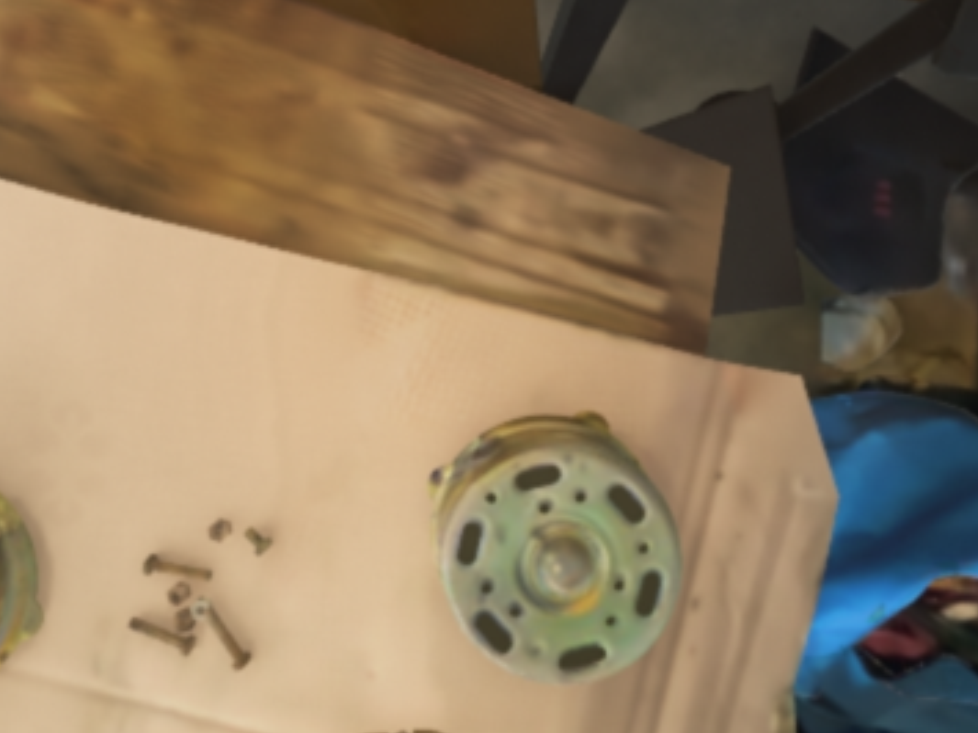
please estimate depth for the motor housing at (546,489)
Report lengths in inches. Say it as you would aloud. Six inches.
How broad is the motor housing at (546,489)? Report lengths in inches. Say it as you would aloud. Three inches.
